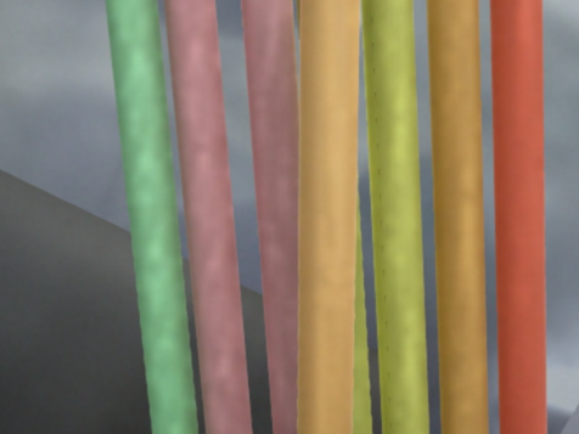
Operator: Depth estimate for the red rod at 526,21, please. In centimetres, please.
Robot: I'd say 9.2 centimetres.
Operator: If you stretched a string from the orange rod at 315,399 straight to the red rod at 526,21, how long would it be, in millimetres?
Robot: About 48 millimetres apart.
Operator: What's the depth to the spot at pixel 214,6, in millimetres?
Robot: About 97 millimetres.
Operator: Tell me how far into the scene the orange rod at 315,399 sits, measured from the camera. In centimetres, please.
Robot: 8.6 centimetres, roughly.
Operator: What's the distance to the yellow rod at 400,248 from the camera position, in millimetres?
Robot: 98 millimetres, roughly.
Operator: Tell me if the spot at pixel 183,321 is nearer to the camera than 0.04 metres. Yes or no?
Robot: No
